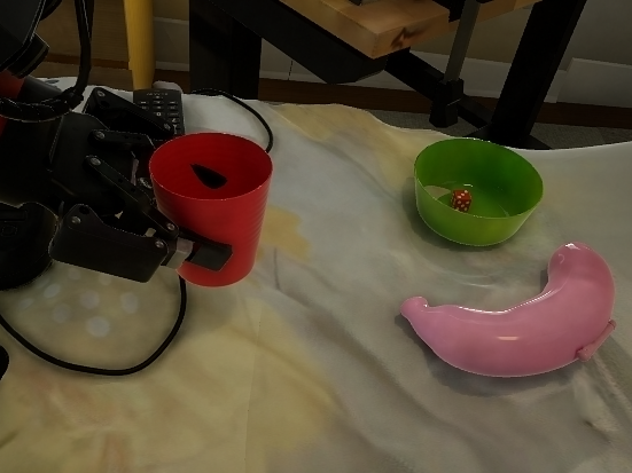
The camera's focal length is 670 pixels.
[request] will need to grip the green bowl located at <509, 198>, how wide is it
Report lengths in millimetres.
[reply] 120
[request] Depth estimate for the green bowl located at <509, 198>, please. Report lengths in millimetres.
[reply] 663
[request] Is the red cup or the pink curved toy the nearer one?
[reply] red cup
[request] Compute the norm of the vector from the red cup located at <211, 220> to the pink curved toy located at <586, 302>. Report lengths in millimetres.
[reply] 276
